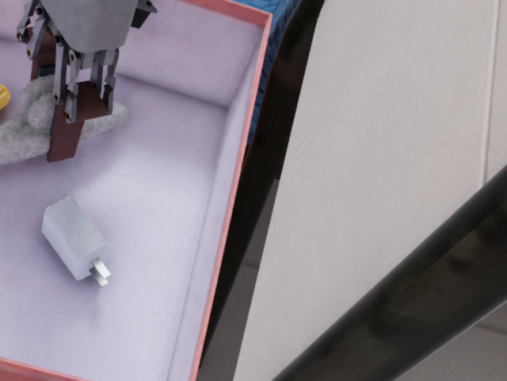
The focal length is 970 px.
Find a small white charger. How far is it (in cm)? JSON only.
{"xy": [88, 255], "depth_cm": 65.2}
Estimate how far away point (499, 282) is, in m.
0.27
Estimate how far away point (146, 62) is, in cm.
77.2
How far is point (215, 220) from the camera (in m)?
0.66
